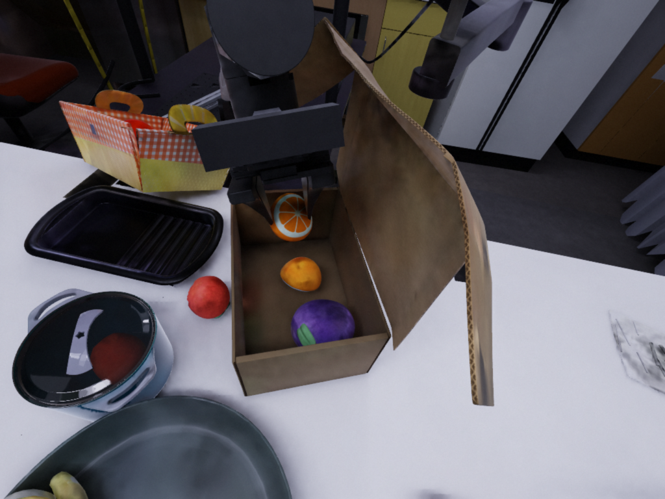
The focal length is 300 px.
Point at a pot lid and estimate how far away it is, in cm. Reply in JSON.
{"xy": [71, 347], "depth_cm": 26.4}
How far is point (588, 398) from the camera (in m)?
0.394
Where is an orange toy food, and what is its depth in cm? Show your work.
Pixel: (306, 273)
Edge pixels: (289, 261), (316, 289)
Span in the image = sqrt((316 - 289)^2 + (289 - 261)^2) = 39 px
Real span: about 5.6 cm
Distance from the camera = focal length * real span / span in the image = 300 * 5.6 / 39 = 43.1 cm
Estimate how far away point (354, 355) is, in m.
0.314
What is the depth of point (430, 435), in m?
0.343
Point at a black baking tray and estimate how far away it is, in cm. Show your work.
Pixel: (102, 244)
Edge pixels: (43, 215), (213, 252)
Span in the image = sqrt((213 - 43)^2 + (252 - 215)^2) = 174 px
Real span: about 25.6 cm
Distance from the camera = focal length * real span / span in the image = 300 * 25.6 / 174 = 44.1 cm
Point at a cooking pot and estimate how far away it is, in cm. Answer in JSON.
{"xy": [132, 394], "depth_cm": 26.0}
